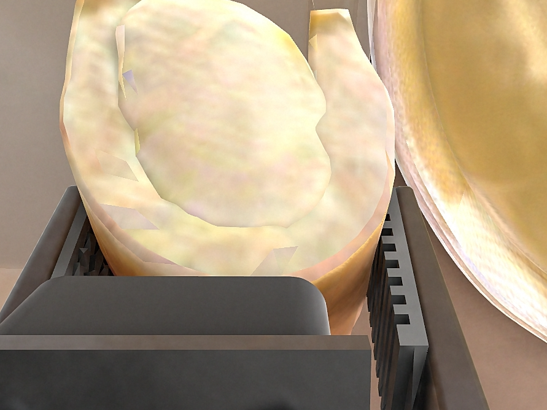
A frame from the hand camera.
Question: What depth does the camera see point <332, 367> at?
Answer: 3.9 cm

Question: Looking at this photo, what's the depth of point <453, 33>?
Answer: 18.5 cm

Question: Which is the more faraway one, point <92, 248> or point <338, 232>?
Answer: Point <92, 248>

